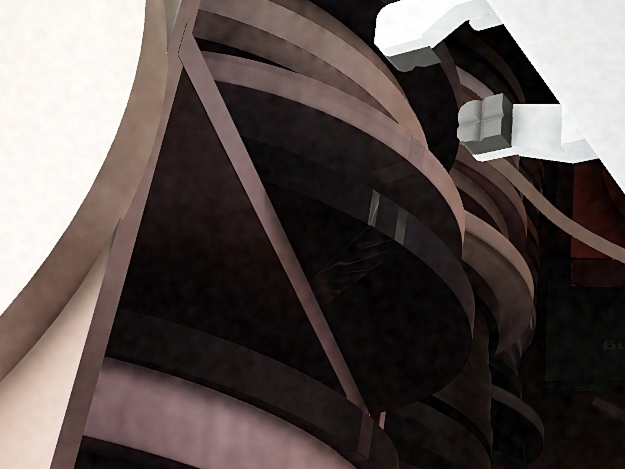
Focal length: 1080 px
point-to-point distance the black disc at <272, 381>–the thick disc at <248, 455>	4.0 cm
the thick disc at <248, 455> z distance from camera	55.4 cm
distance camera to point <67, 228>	38.4 cm
